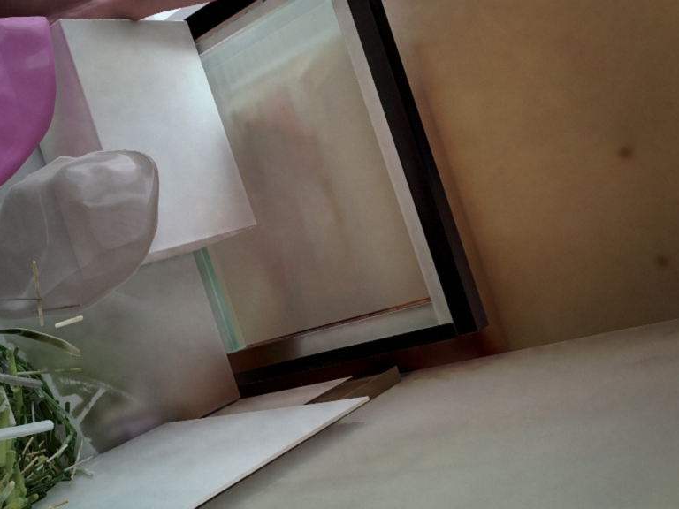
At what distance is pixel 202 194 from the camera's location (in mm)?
1153

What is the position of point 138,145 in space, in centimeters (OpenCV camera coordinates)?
(-27.5, -14.9, 108.9)

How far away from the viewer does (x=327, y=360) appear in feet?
3.927

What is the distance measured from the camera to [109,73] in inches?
42.63

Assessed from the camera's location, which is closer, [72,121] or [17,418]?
[17,418]

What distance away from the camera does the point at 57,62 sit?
1064mm

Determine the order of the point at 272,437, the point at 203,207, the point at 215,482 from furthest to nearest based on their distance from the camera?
1. the point at 203,207
2. the point at 272,437
3. the point at 215,482

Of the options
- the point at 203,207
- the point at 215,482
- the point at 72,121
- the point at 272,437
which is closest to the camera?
the point at 215,482

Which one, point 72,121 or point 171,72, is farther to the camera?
point 171,72

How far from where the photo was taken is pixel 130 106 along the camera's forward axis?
1096 millimetres

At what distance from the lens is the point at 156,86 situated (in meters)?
1.139

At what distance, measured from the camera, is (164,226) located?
1.088 metres

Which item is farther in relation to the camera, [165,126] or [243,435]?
[165,126]

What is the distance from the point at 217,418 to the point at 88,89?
472 mm

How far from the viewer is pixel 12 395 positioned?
35.86 inches

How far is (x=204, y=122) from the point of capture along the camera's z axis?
46.87 inches

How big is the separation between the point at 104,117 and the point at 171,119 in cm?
11.2

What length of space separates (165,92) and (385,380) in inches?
20.23

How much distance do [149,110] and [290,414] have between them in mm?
468

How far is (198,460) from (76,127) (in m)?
0.483

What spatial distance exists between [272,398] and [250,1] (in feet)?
1.927

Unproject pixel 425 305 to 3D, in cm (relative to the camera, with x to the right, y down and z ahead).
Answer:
(11.5, 6.8, 108.4)

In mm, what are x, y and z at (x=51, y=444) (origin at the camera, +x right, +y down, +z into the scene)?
(-343, 226, 947)
